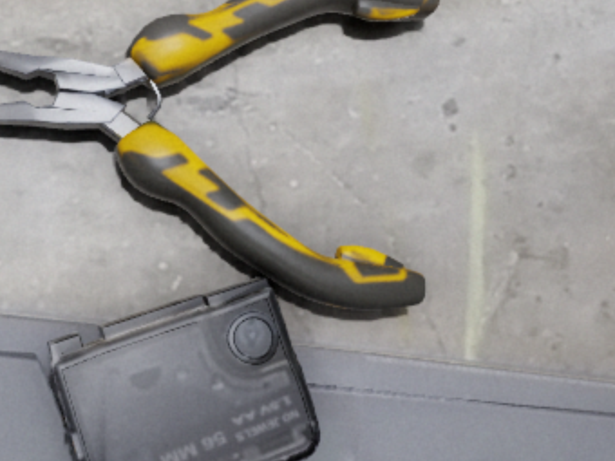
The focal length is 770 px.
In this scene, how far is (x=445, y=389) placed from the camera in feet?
0.733

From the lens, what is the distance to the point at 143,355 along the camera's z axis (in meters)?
0.184

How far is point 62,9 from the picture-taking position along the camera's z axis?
0.656 ft

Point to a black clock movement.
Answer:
(167, 442)

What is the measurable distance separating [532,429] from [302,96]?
0.115 m

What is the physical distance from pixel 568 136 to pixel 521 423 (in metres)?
0.087

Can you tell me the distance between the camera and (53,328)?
191 millimetres

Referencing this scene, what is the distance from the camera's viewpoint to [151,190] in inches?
7.47

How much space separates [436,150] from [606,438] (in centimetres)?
9.6

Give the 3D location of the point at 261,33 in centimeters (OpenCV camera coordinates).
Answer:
(-1.3, -5.3, 20.5)

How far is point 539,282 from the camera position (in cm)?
23.9

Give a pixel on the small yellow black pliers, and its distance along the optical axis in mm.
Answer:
[245,22], 197 mm

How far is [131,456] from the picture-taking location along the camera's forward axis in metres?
0.179

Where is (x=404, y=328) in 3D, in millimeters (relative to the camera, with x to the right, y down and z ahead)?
(26, 27, 224)

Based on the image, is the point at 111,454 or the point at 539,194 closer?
the point at 111,454

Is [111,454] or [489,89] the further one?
[489,89]

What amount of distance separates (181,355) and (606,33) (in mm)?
168

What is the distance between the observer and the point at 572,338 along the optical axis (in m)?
0.240
